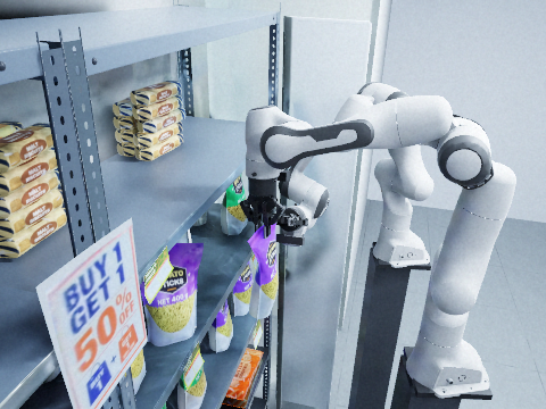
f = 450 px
relative depth the purple snack packet at pixel <264, 256> wrt the cream biscuit packet at pixel <49, 183> = 27 cm.
measured depth of the spot at pixel <166, 301> = 116 cm.
depth reading for the spot at pixel <178, 138> = 148 cm.
range to the spot at pixel <259, 310> = 128 cm.
depth reading for the spot at pixel <221, 389> = 155 cm.
range to the spot at pixel <286, 28> = 163 cm.
